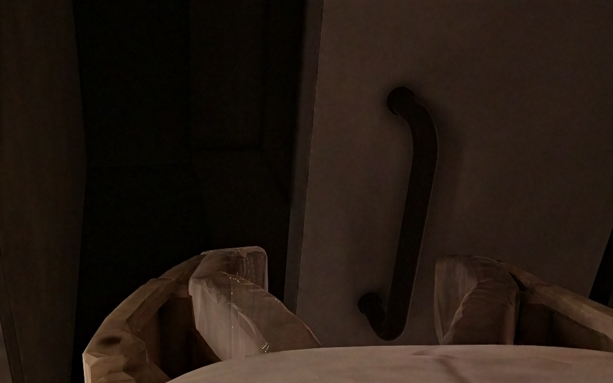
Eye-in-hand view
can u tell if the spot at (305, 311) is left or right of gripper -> Left.
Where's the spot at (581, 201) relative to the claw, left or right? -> Right.
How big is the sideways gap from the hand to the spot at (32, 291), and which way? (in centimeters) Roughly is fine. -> 16 centimeters to the left.
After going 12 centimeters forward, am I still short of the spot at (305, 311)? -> Nope.
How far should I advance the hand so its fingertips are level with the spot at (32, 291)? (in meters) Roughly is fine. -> 0.16 meters.
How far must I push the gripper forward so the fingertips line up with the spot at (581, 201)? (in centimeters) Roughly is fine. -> 10 centimeters.
